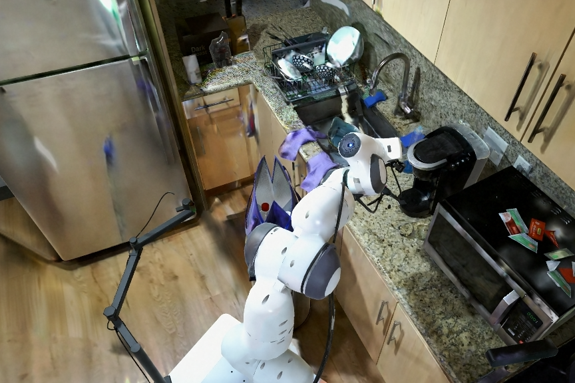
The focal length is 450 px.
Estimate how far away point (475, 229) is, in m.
1.385
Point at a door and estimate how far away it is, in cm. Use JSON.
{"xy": [214, 139], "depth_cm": 254.6}
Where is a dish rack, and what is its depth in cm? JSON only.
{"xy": [287, 86], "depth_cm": 229.3}
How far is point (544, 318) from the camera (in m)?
1.220
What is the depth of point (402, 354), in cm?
178.3
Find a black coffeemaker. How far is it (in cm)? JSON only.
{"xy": [435, 168], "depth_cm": 156.1}
